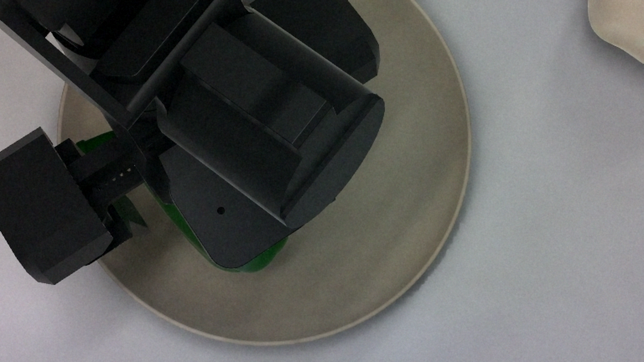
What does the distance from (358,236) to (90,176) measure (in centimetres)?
18.9

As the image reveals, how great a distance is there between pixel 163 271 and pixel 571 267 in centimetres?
23.0

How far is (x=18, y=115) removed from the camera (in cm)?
68.0

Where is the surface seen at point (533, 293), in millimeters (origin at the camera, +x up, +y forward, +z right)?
(-64, 691, 120)

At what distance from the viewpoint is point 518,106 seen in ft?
2.302

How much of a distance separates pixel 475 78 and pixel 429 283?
121mm

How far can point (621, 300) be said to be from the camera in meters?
0.694

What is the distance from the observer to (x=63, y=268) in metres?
0.538

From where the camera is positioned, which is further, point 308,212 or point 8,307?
point 8,307

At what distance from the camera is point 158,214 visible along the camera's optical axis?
67.4 cm

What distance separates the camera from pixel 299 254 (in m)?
0.678

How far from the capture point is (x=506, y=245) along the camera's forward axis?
2.273ft

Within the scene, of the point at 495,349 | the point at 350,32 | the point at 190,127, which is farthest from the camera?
the point at 495,349

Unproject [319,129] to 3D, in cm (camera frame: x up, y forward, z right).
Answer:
(1.7, 40.6, -0.1)

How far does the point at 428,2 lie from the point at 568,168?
0.410 ft

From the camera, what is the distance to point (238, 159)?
421 mm

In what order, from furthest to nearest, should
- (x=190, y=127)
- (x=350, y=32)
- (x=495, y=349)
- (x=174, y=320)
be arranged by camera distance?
(x=495, y=349), (x=174, y=320), (x=350, y=32), (x=190, y=127)

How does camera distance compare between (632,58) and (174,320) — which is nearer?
(174,320)

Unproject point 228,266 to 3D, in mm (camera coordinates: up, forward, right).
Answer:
(-35, 501, -38)

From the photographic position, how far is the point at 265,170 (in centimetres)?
41.7

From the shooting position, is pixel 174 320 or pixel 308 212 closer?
pixel 308 212

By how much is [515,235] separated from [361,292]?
0.096 meters

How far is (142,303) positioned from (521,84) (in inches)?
9.80
